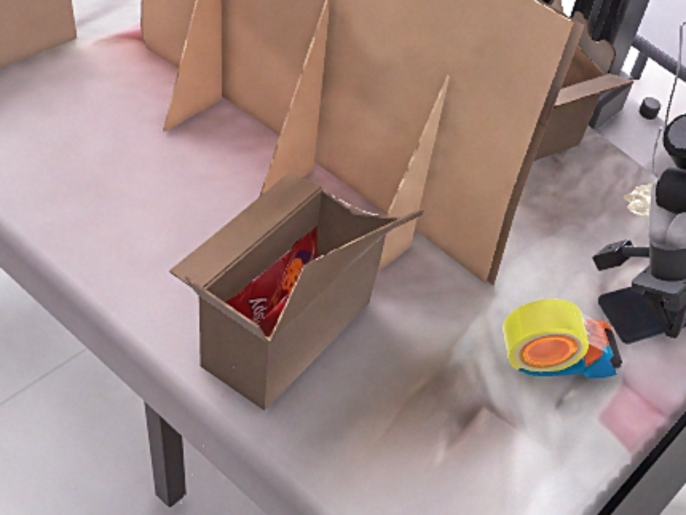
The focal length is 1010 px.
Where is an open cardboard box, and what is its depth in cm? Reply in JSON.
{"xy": [292, 203], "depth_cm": 116.2}
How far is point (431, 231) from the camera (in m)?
1.35
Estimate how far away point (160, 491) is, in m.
1.57
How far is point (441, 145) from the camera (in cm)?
122.4
